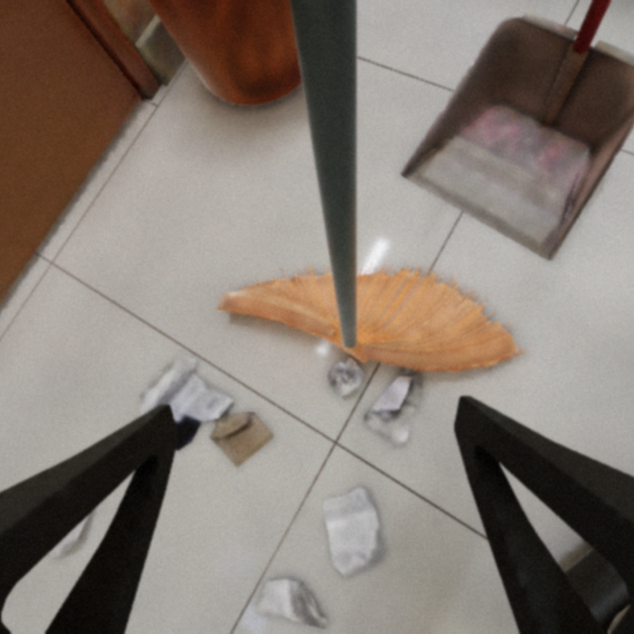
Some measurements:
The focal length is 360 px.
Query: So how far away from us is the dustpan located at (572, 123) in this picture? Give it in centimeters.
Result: 54.8 cm.
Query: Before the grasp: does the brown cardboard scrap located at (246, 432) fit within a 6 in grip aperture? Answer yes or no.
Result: Yes.
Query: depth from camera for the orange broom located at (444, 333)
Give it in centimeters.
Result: 52.0 cm.
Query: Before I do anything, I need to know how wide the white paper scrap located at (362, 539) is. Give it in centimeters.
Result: 7.1 cm.
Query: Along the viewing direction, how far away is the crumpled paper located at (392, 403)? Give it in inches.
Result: 20.0 in.
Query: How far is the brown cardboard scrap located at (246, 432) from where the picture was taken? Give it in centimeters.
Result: 54.8 cm.
